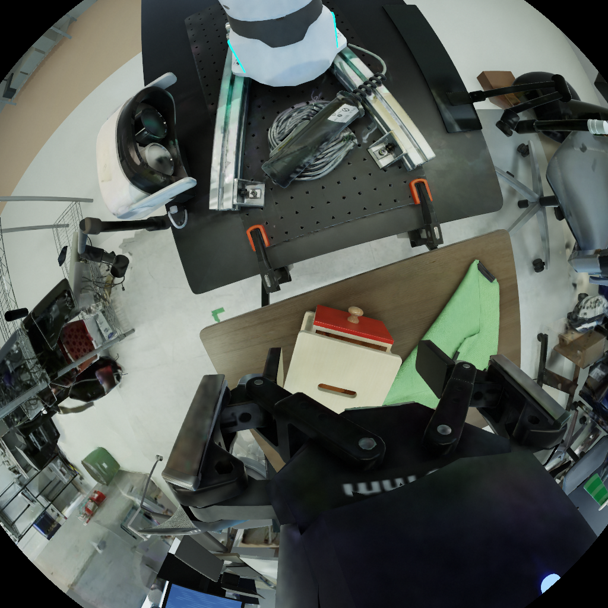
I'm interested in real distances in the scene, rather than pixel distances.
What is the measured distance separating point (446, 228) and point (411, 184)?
85.1 cm

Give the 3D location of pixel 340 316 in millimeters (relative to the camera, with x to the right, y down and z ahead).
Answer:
(55, 19, 387)

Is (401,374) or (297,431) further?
(401,374)

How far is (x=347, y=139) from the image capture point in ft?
1.08

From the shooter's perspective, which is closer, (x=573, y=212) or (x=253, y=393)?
(x=253, y=393)

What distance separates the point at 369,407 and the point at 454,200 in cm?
40.7

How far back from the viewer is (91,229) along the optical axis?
0.23 m

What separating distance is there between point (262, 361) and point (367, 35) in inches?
26.08

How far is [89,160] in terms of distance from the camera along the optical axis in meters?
1.10

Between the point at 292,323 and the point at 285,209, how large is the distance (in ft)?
0.63

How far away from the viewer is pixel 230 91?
0.31m

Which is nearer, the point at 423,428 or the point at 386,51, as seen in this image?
the point at 423,428

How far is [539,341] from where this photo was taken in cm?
107.9

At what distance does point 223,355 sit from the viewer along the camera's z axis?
0.48m

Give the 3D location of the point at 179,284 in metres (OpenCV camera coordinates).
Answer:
(-0.639, -0.099, 1.223)

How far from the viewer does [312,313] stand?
0.43 metres

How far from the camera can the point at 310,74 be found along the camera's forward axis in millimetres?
270
